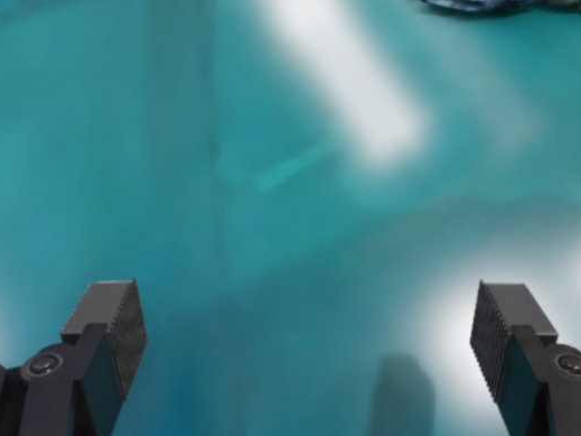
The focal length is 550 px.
alignment offset from the gripper axis to the surface at (x=66, y=83) (inches; count right and up as positive): (-3, +1)
Up or down in image to aim the jaws at the surface at (x=336, y=36): up
TCP to the surface at (x=66, y=83) along tool axis (inches): 3
the surface at (x=336, y=36) L/R of the fingertips: right
gripper approach offset of the surface at (x=336, y=36) (inches): 4
